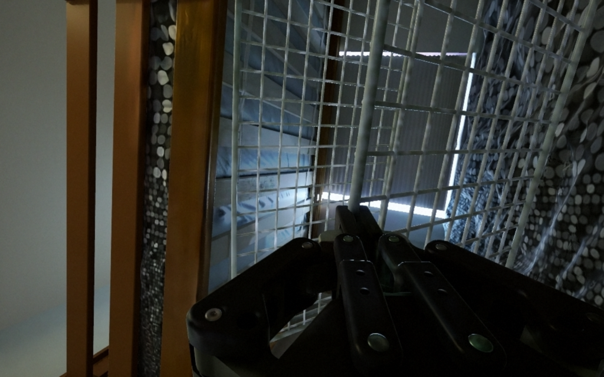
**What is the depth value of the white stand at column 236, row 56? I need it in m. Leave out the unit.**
0.289

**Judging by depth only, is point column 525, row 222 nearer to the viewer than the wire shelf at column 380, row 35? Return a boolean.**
false

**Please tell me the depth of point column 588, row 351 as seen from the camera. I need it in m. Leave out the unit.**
0.080

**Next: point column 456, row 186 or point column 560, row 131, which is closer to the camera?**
point column 456, row 186

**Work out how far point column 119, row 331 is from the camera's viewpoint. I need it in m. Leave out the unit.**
0.717

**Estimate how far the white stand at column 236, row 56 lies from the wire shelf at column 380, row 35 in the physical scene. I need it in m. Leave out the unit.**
0.194

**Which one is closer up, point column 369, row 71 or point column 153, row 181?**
point column 369, row 71

